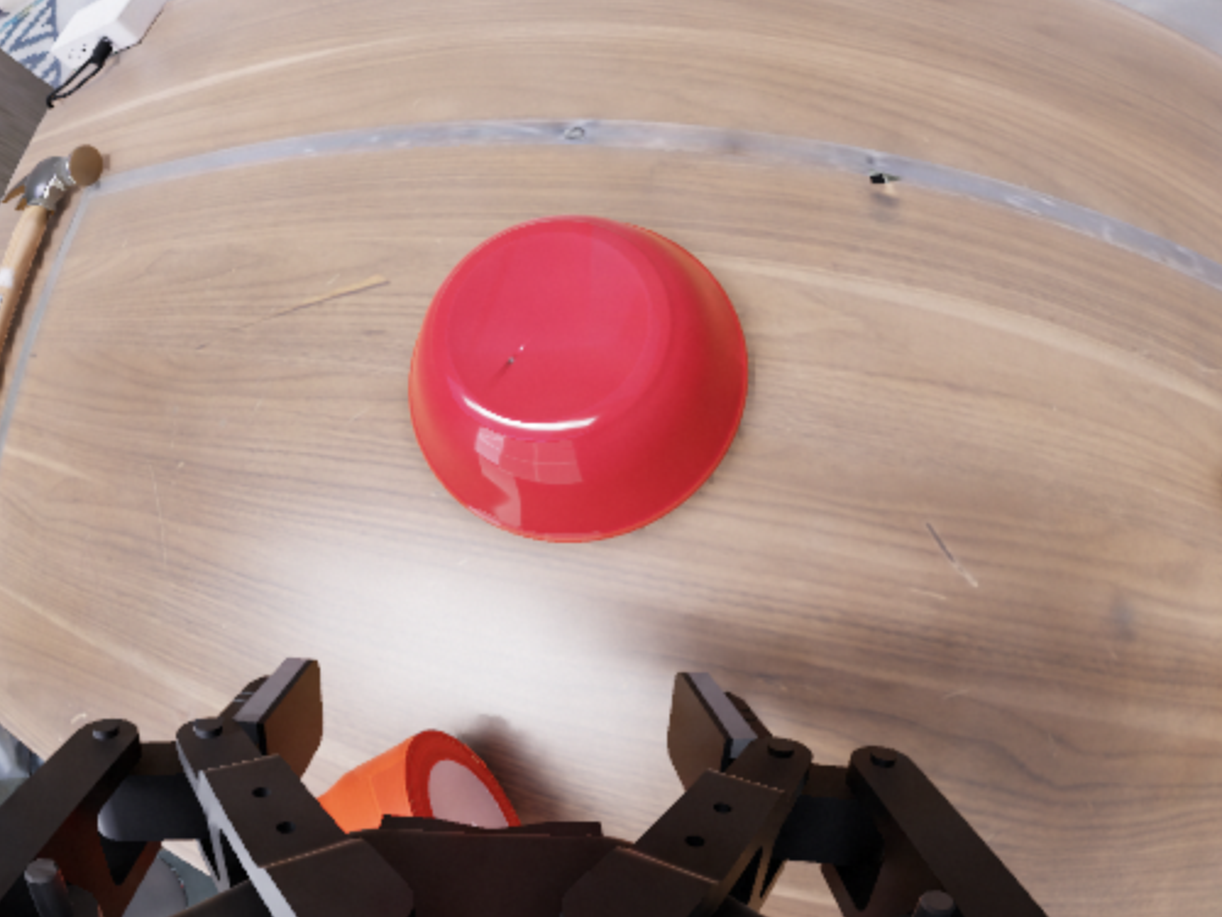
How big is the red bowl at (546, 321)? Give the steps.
True span ≈ 14.8 cm
Edge pixels: (408, 379), (747, 379)
Apparent span = 747 - 408 = 339 px
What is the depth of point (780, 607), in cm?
26.3
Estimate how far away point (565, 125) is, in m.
0.32
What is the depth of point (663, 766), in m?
0.27
